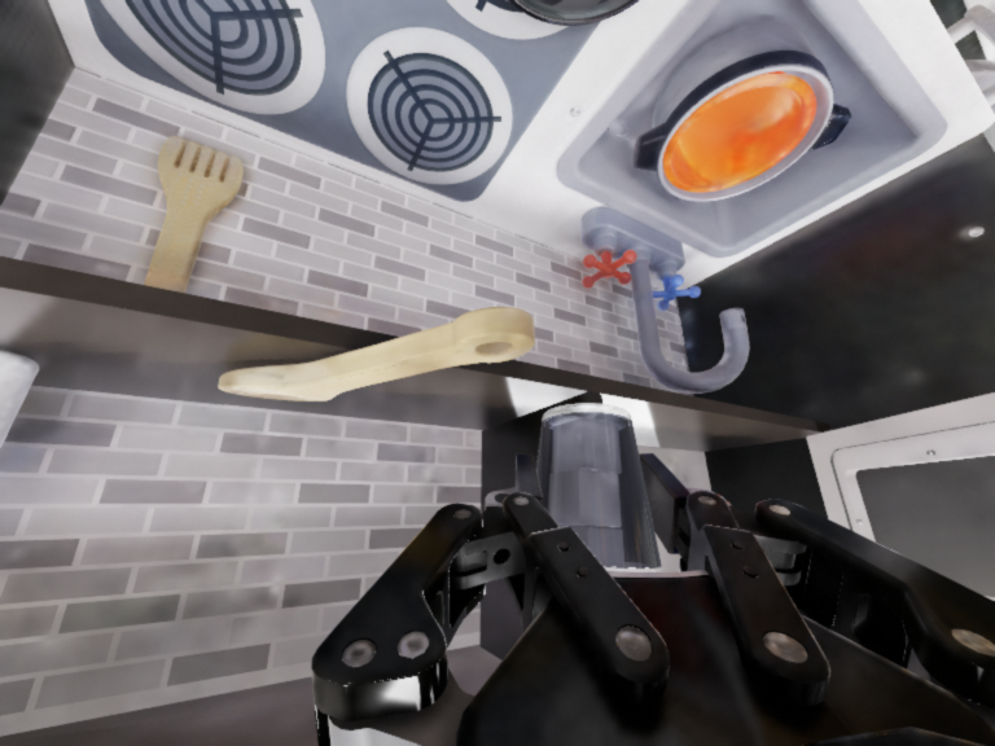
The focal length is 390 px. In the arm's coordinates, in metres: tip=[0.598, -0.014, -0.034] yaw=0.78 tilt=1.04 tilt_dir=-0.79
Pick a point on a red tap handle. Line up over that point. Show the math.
Red tap handle: pixel (610, 271)
Spot straight below the gripper: (577, 427)
Error right in the image ≈ 0.073 m
Error up in the image ≈ -0.137 m (as if seen from straight overhead; perspective puts the point's pixel above the landing spot)
Image right, in the arm's axes = (cos(yaw), sin(yaw)) = (cos(0.78), sin(0.78)) = (0.711, 0.703)
Image up, in the arm's axes = (-sin(yaw), cos(yaw)) = (-0.703, 0.711)
Move = error right × image right + error up × image up = 0.073 × (0.711, 0.703) + (-0.137) × (-0.703, 0.711) = (0.148, -0.046) m
Target = tip + move = (0.598, -0.014) + (0.148, -0.046) = (0.746, -0.060) m
Length of the move = √(0.148² + (-0.046)²) = 0.155 m
Already lined up (within 0.02 m)? 0.155 ≥ 0.02, so no
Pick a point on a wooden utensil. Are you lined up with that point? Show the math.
Wooden utensil: pixel (207, 179)
Spot straight below the gripper: (577, 427)
Error right in the image ≈ -0.229 m
Error up in the image ≈ -0.031 m (as if seen from straight overhead; perspective puts the point's pixel above the landing spot)
Image right, in the arm's axes = (cos(yaw), sin(yaw)) = (cos(0.78), sin(0.78)) = (0.711, 0.703)
Image up, in the arm's axes = (-sin(yaw), cos(yaw)) = (-0.703, 0.711)
Move = error right × image right + error up × image up = -0.229 × (0.711, 0.703) + (-0.031) × (-0.703, 0.711) = (-0.141, -0.183) m
Target = tip + move = (0.598, -0.014) + (-0.141, -0.183) = (0.457, -0.197) m
Length of the move = √((-0.141)² + (-0.183)²) = 0.231 m
Lined up (within 0.02 m)? 0.231 ≥ 0.02, so no
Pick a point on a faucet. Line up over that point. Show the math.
Faucet: pixel (663, 373)
Spot straight below the gripper: (577, 427)
Error right in the image ≈ 0.114 m
Error up in the image ≈ -0.154 m (as if seen from straight overhead; perspective puts the point's pixel above the landing spot)
Image right, in the arm's axes = (cos(yaw), sin(yaw)) = (cos(0.78), sin(0.78)) = (0.711, 0.703)
Image up, in the arm's axes = (-sin(yaw), cos(yaw)) = (-0.703, 0.711)
Move = error right × image right + error up × image up = 0.114 × (0.711, 0.703) + (-0.154) × (-0.703, 0.711) = (0.189, -0.029) m
Target = tip + move = (0.598, -0.014) + (0.189, -0.029) = (0.787, -0.043) m
Length of the move = √(0.189² + (-0.029)²) = 0.191 m
Already lined up (within 0.02 m)? 0.191 ≥ 0.02, so no
